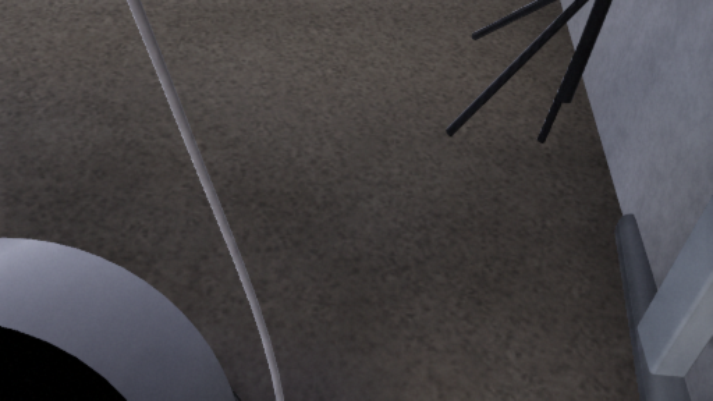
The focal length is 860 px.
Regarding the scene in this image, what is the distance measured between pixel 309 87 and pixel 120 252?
0.49 meters

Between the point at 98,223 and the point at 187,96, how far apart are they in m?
0.32

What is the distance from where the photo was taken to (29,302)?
1.8 centimetres

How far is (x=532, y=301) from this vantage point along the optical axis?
3.985 feet

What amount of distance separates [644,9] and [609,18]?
0.15 m

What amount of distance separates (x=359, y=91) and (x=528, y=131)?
303 millimetres

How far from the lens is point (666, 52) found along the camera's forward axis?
129.3 centimetres

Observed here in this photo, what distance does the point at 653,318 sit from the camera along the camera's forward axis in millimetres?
1110

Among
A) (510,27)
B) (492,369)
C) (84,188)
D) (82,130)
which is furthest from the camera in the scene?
(510,27)

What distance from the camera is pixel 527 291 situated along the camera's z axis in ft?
4.02

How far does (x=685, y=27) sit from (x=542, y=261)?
15.55 inches

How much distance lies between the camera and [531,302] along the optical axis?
121.2 cm

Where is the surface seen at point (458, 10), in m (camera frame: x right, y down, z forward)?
(0.210, -0.391, 1.768)

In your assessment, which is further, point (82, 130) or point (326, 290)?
point (82, 130)

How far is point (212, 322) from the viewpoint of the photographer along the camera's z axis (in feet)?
3.66

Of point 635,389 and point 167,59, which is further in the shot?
point 167,59

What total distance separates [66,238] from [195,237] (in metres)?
0.17

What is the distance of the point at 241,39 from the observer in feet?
5.21

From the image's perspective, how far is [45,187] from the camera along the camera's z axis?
1.25m

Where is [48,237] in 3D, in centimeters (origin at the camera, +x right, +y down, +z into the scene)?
(-42.4, 5.1, 118.2)

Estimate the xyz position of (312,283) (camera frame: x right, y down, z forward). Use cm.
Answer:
(-6.0, 11.4, 118.5)

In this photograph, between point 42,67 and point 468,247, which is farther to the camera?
point 42,67

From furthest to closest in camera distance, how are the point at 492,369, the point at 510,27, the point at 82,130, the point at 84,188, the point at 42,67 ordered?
the point at 510,27 > the point at 42,67 > the point at 82,130 > the point at 84,188 > the point at 492,369
